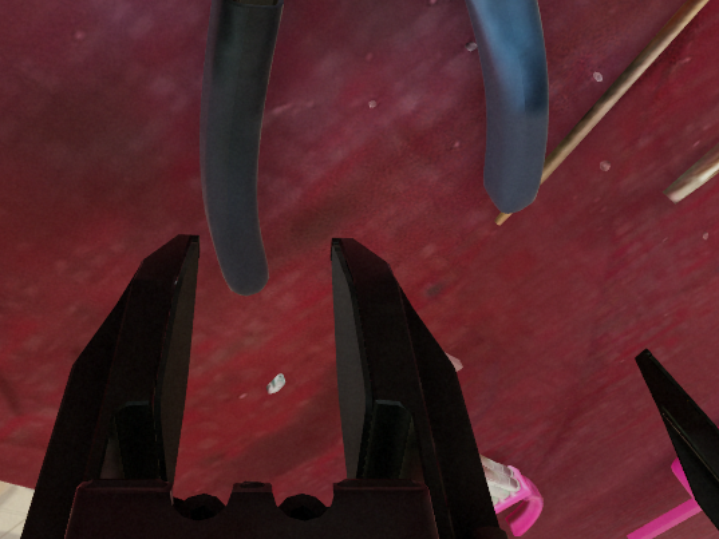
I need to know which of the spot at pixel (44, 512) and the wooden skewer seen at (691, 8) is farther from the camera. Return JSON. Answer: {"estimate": "wooden skewer seen at (691, 8)"}
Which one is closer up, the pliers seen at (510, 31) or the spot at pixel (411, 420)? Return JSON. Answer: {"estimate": "spot at pixel (411, 420)"}
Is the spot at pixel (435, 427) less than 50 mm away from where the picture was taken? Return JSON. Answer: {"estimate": false}
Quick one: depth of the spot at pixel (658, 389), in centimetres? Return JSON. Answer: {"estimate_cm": 21.7}
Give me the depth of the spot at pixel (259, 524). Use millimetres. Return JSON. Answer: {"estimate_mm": 66}
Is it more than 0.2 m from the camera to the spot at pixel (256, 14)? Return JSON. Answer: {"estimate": false}
